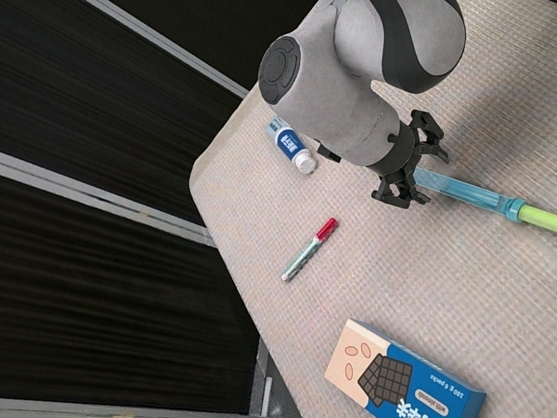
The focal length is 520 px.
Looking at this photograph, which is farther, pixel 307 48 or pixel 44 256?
pixel 44 256

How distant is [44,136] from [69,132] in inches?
2.75

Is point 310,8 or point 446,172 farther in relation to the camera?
point 310,8

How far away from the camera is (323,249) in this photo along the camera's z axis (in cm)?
91.0

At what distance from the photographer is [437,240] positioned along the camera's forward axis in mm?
762

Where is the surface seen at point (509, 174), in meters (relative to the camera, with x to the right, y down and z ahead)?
(0.321, -0.048, 0.717)

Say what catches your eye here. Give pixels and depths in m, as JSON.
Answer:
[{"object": "toy", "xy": [427, 179], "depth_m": 0.774}]

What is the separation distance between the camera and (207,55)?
1.806 m

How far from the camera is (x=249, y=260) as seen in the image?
3.395ft

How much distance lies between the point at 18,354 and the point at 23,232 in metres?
0.295

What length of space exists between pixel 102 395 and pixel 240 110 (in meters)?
0.839

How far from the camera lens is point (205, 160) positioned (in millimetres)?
1258

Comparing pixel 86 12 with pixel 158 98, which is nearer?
pixel 86 12

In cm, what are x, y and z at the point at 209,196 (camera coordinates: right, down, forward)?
(-15.6, -2.8, 119.8)

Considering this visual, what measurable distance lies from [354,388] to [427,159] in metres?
0.364

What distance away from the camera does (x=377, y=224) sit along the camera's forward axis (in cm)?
84.6

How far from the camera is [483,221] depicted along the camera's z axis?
722 mm

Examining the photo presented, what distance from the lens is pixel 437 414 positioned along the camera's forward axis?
635 mm
